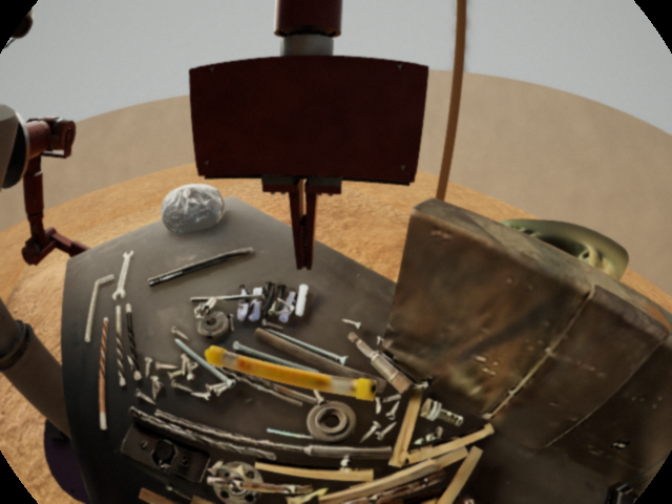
The thick metal ring at <344, 418> and the metal plate at <148, 440> are 0.138 m apart.
Comparing the wooden strip at <327, 473> and the yellow tube at <331, 383>, the smaller distance from the camera belongs to the wooden strip.
Measured from the camera, the metal plate at <148, 440> is 0.119 m away.
Seen from the camera, the thick metal ring at <344, 418> lies at a depth of 0.151 m.
The camera is separated from the metal disc at <221, 491> by 0.102 m.
